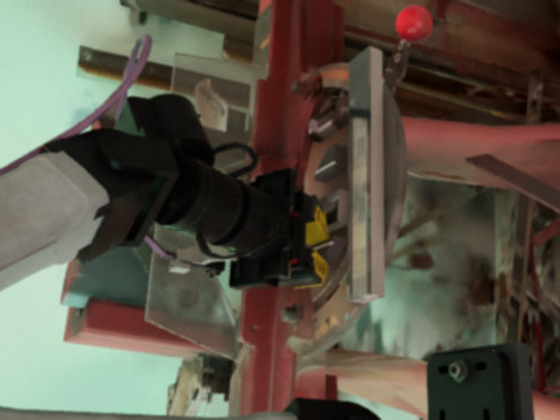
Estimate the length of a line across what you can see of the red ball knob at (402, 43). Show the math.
True span ≈ 8.7 cm
Opposite edges: (383, 76), (424, 7)
Apparent span = √((424 - 383)² + (76 - 7)²) = 80 px
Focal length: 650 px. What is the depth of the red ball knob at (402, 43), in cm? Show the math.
Distance = focal length · true span / apparent span = 650 · 8.7 / 80 = 70.7 cm
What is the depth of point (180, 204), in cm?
47.9
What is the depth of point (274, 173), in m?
0.577
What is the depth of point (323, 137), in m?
0.709
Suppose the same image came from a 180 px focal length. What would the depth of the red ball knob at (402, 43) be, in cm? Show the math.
Distance = focal length · true span / apparent span = 180 · 8.7 / 80 = 19.6 cm
